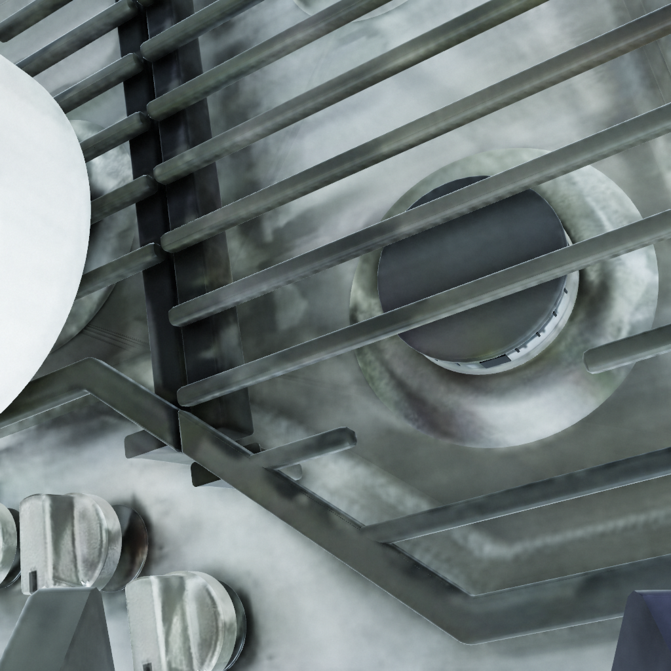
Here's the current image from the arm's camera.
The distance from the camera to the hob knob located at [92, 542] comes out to 13 in.
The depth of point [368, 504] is 13 in.
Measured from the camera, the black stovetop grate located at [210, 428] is 12 in away.
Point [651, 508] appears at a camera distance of 11 in.
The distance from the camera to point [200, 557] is 13 in.
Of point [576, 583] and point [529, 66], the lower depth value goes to point [576, 583].
